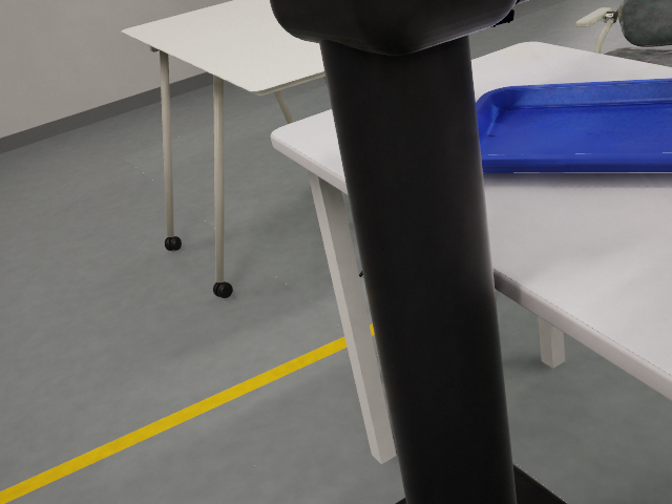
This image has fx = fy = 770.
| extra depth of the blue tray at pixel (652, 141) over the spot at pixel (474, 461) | 20 centimetres |
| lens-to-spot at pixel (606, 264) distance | 78 centimetres |
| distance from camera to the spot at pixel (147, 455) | 183 centimetres |
